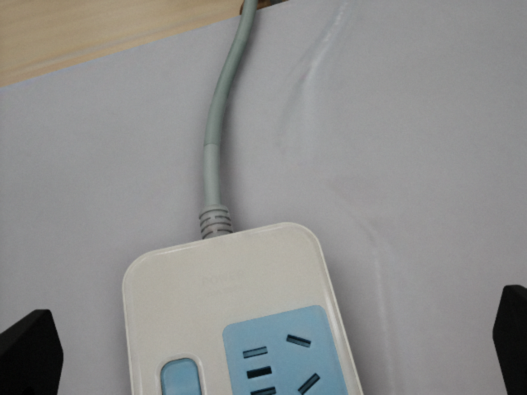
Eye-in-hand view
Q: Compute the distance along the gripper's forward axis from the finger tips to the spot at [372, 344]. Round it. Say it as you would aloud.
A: Seven centimetres.
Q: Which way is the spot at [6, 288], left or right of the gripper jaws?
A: Left.
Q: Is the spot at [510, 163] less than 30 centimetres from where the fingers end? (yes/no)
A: Yes.
